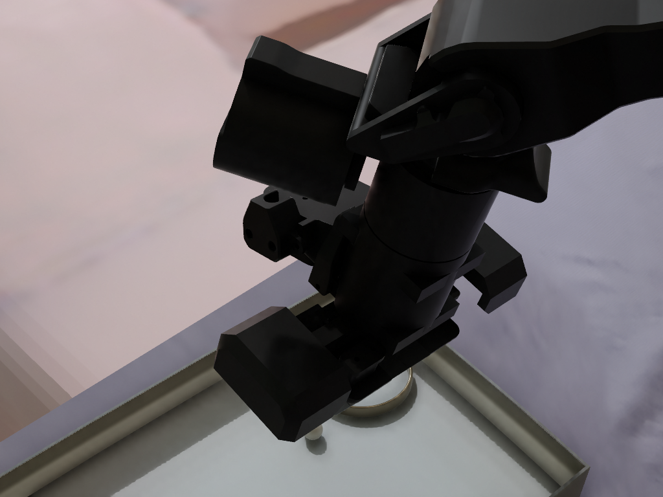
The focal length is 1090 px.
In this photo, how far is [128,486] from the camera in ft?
2.183

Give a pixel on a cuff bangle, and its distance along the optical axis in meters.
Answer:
[384,406], 0.698 meters

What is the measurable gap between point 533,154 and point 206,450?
1.031 ft

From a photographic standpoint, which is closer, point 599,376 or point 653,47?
point 653,47

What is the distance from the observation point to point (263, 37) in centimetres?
48.7

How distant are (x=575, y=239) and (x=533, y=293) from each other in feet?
0.229

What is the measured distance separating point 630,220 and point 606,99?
424 mm

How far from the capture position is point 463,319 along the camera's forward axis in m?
0.768

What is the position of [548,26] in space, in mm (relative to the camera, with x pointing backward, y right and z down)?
(-426, 85, -87)

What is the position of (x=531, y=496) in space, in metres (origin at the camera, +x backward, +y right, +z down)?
(-0.658, 0.121, 0.150)

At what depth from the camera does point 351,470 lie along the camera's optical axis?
26.49 inches

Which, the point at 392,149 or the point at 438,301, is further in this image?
the point at 438,301

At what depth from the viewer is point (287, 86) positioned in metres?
0.481

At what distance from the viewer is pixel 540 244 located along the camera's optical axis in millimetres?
823

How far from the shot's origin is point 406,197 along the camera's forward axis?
0.490 meters

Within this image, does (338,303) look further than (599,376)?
No

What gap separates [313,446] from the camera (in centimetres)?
68.6

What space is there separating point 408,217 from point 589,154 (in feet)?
1.468
